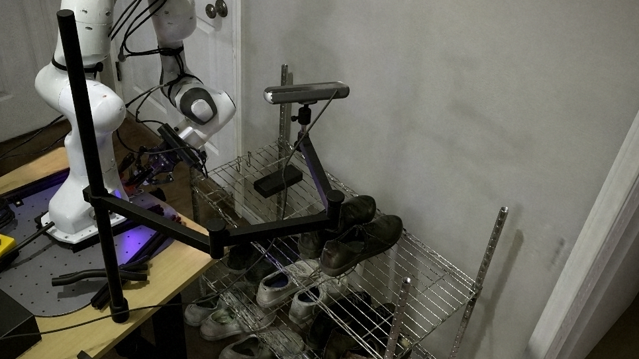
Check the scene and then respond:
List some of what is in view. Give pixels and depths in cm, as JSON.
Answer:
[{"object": "wire shoe rack", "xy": [393, 338], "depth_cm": 150.7}, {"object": "black shoe", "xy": [375, 235], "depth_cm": 180.5}]

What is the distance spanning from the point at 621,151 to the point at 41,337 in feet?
4.363

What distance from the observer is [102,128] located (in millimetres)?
1405

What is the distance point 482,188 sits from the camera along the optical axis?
1.708 m

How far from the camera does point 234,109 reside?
67.62 inches

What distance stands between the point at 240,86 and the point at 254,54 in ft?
0.567

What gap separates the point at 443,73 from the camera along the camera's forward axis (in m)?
1.649

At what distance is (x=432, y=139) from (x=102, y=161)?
887mm

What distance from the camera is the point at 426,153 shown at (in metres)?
1.814

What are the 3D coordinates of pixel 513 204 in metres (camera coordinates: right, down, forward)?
(0.515, 0.067, 1.651)

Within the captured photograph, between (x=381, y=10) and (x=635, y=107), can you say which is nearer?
(x=635, y=107)

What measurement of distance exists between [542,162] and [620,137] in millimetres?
211

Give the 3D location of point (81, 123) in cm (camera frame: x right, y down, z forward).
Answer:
(-41.0, -9.7, 108.3)

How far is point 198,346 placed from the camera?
7.385ft

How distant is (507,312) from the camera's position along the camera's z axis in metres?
1.828

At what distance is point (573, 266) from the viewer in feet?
5.150

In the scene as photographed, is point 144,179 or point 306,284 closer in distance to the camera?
point 144,179

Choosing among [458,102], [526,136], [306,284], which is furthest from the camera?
[306,284]
